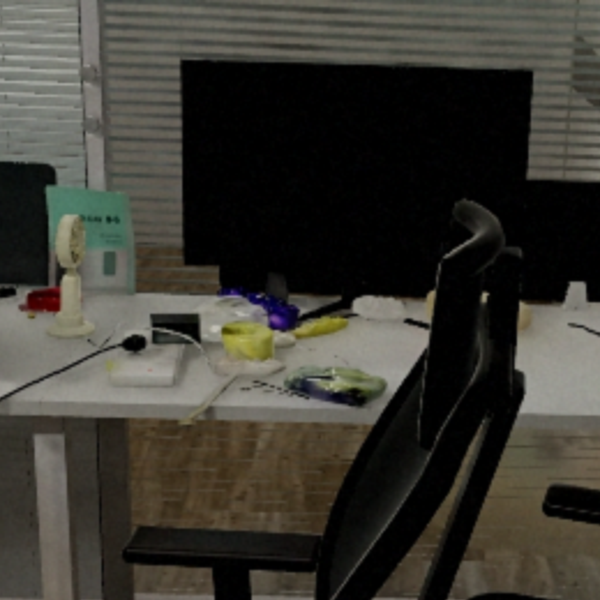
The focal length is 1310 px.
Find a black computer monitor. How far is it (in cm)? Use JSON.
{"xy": [285, 153], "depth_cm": 234.4}
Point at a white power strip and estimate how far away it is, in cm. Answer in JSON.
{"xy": [128, 363], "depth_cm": 208.9}
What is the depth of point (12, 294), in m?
2.49
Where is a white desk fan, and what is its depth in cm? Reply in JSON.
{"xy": [65, 241], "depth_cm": 220.0}
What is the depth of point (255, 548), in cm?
176.6
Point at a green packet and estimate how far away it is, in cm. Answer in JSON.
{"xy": [340, 386], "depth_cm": 202.7}
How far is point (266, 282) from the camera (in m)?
2.54
